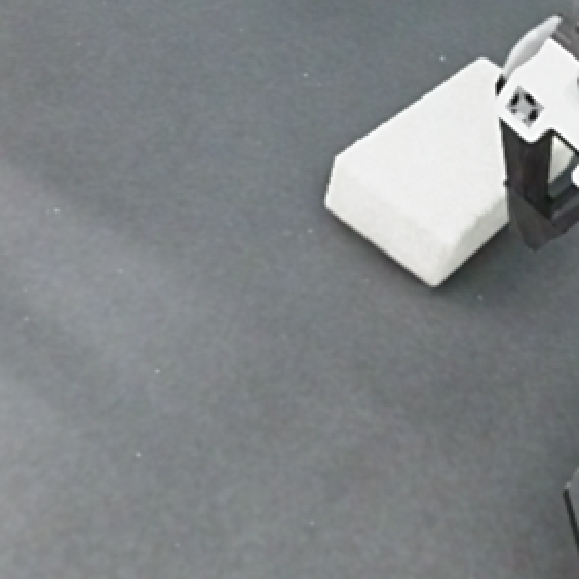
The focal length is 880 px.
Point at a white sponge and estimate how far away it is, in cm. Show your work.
Location: (446, 194)
Edge pixels: (395, 117), (497, 229)
Size in the image = √((497 - 395)² + (229 - 117)²) = 151 px
Physical size ≈ 6.2 cm
Depth = focal length · physical size / size in the image = 880 · 6.2 / 151 = 36.1 cm
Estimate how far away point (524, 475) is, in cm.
29.2
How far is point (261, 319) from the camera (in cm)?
31.7
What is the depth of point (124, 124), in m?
0.38
